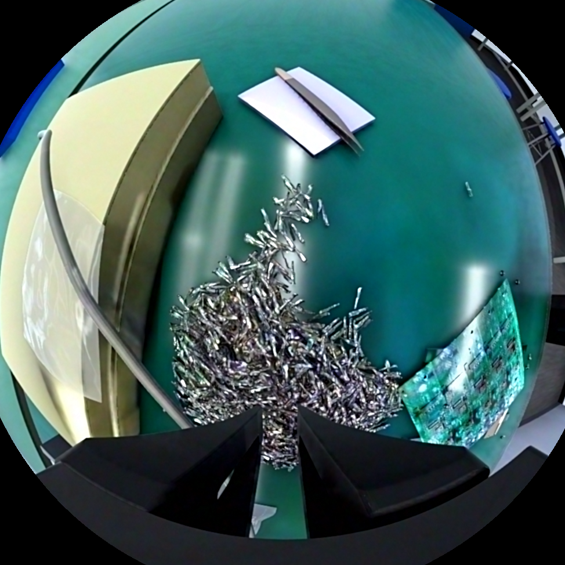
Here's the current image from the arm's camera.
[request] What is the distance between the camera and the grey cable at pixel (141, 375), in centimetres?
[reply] 8.0 centimetres
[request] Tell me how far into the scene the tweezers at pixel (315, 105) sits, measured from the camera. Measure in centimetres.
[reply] 12.4 centimetres
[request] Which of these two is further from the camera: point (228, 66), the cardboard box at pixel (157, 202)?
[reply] point (228, 66)
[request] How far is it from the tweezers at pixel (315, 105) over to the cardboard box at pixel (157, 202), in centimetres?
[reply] 13.1 centimetres
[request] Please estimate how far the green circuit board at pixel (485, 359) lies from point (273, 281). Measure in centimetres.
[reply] 19.3 centimetres
